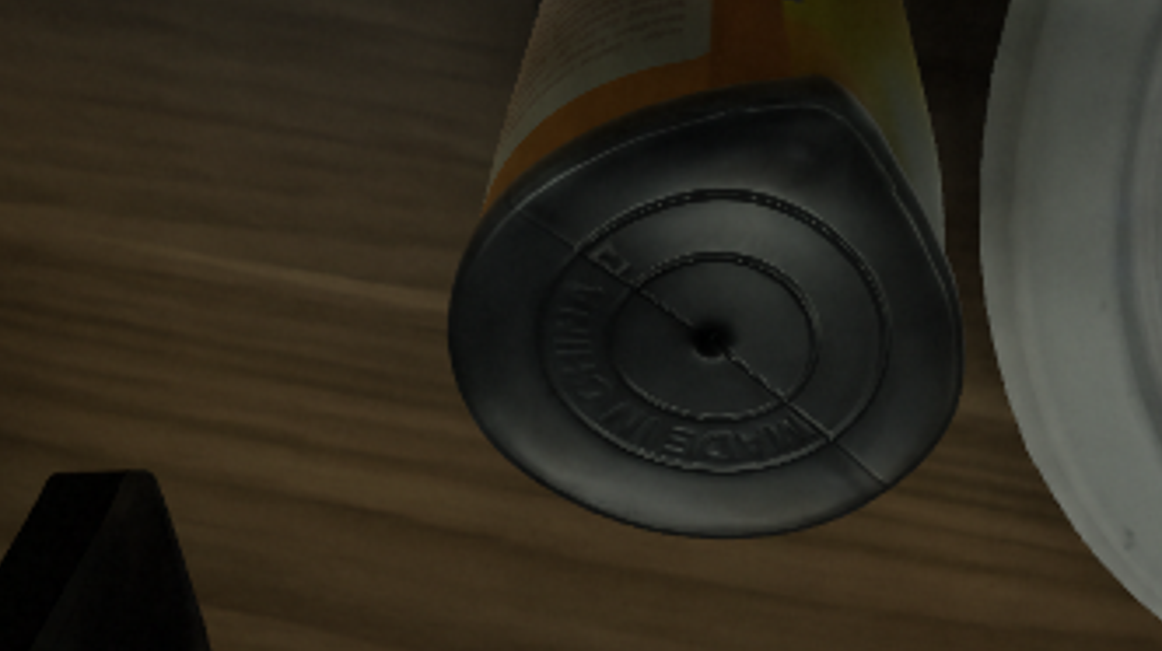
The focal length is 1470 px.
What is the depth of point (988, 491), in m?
0.221
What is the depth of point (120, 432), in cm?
21.5
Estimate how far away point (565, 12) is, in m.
0.140
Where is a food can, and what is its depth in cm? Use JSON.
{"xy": [761, 257], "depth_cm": 12.0}
